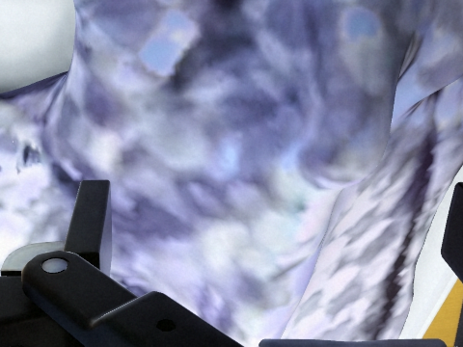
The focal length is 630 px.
What's the planar correction from the current tool axis to the surface at x=336, y=207?
A) left: 2.4 centimetres, then down: 1.4 centimetres
B) right: 2.4 centimetres, then down: 1.4 centimetres
Answer:
B) right: 2.4 centimetres, then down: 1.4 centimetres
Which way and how far, horizontally and vertically, to line the fingers up with the surface at x=427, y=258?
A) right: 8.9 centimetres, then up: 7.5 centimetres
B) right: 8.9 centimetres, then down: 7.5 centimetres
C) left: 8.9 centimetres, then down: 7.5 centimetres
D) left: 8.9 centimetres, then up: 7.5 centimetres
Answer:
B) right: 8.9 centimetres, then down: 7.5 centimetres
Operator question: is the surface at x=372, y=189 to the gripper's left in this view?
A) Yes
B) No
Answer:
B) No
